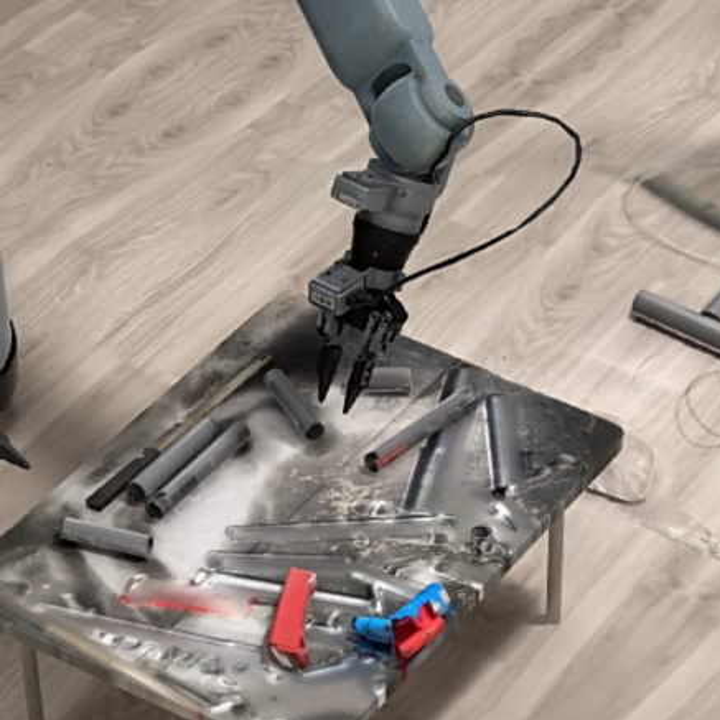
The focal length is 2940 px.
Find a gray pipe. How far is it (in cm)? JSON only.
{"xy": [411, 439], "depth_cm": 300.3}
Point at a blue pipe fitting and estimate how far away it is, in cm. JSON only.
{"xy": [424, 628], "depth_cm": 278.1}
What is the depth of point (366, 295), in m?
2.877
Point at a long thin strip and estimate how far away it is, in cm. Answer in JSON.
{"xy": [119, 486], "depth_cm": 295.9}
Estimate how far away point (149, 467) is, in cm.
296.2
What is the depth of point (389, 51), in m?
2.889
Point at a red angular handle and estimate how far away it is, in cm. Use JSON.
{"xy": [292, 651], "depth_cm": 275.9}
